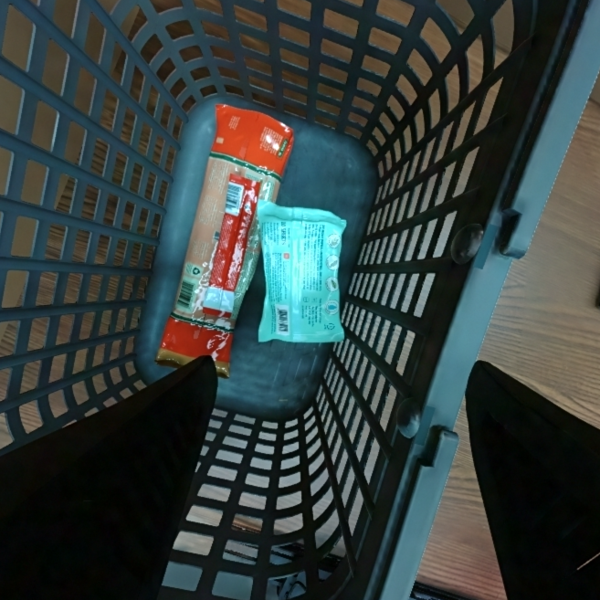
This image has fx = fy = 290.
Input: Which is closer to the end-of-arm tool, the wet wipes packet near [308, 247] or the red stick packet near [233, 236]?
a: the red stick packet b: the wet wipes packet
Output: b
Input: How far past the fingertips, in the pointing direction, is the grey plastic basket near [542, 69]?
a: 9.4 centimetres b: 6.5 centimetres
Output: a
Input: How far should you strafe to line up with the grey plastic basket?
a: left 8.6 centimetres b: right 8.6 centimetres
Output: b
Input: How far ahead of the fingertips, in the direction they point, is pixel [52, 422]?
a: 4.3 centimetres b: 7.6 centimetres
Output: b
